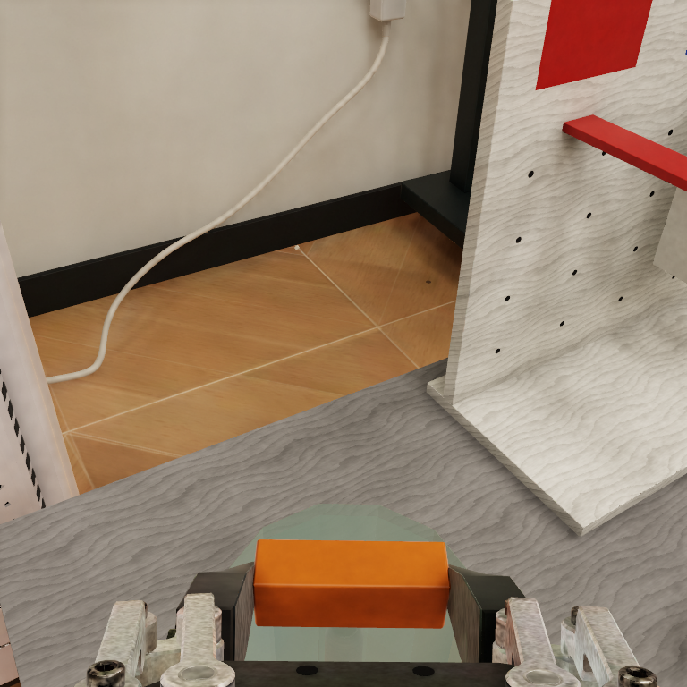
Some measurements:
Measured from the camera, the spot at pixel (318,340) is 39 inches away.
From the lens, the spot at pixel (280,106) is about 41 inches away.
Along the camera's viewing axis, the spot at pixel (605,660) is 5 inches out.
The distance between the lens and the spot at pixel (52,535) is 16 inches.
